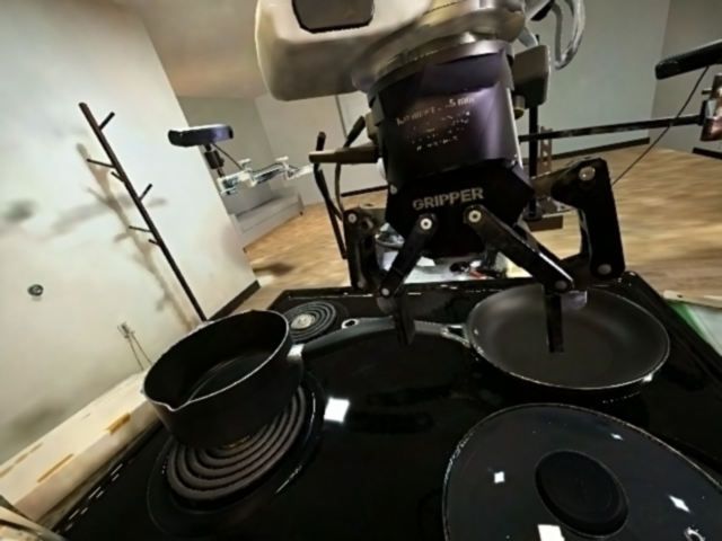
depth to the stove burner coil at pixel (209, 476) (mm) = 349
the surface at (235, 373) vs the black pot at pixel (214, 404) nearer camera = black pot at pixel (214, 404)
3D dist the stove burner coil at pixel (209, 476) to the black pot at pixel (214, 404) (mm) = 89
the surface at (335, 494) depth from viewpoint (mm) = 314
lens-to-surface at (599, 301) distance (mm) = 413
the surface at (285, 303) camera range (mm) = 737
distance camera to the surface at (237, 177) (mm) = 743
